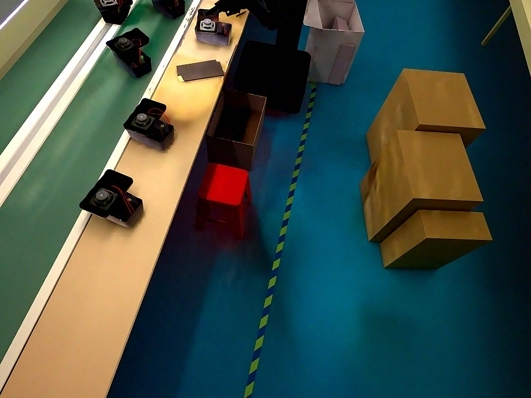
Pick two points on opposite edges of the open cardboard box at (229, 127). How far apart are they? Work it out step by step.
Physical size ≈ 41.9 cm
Edge pixels: (210, 123), (260, 134)
Size in pixels = √((260 − 210)² + (134 − 123)²) = 51 px
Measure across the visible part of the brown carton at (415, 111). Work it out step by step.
Physical size ≈ 74.1 cm
Edge pixels: (374, 119), (474, 101)
Size in pixels = √((474 − 374)² + (119 − 101)²) = 102 px
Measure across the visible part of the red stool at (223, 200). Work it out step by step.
Physical size ≈ 40.8 cm
Edge pixels: (218, 223), (231, 166)
Size in pixels = √((231 − 218)² + (223 − 166)²) = 58 px
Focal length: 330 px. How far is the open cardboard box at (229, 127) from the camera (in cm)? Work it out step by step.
Distance from the camera = focal length × physical size ÷ size in pixels = 330 × 41.9 ÷ 51 = 271.1 cm
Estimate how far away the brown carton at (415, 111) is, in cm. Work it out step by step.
Distance from the camera = focal length × physical size ÷ size in pixels = 330 × 74.1 ÷ 102 = 239.7 cm
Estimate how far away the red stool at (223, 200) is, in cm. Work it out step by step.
Distance from the camera = focal length × physical size ÷ size in pixels = 330 × 40.8 ÷ 58 = 232.1 cm
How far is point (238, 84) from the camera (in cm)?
278.2
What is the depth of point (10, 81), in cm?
199.1
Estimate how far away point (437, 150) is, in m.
2.13
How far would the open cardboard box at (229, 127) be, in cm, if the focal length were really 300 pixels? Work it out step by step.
Distance from the camera = focal length × physical size ÷ size in pixels = 300 × 41.9 ÷ 51 = 246.5 cm
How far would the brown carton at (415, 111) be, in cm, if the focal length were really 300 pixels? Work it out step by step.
Distance from the camera = focal length × physical size ÷ size in pixels = 300 × 74.1 ÷ 102 = 217.9 cm
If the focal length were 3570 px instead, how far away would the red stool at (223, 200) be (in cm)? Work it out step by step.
Distance from the camera = focal length × physical size ÷ size in pixels = 3570 × 40.8 ÷ 58 = 2511.3 cm
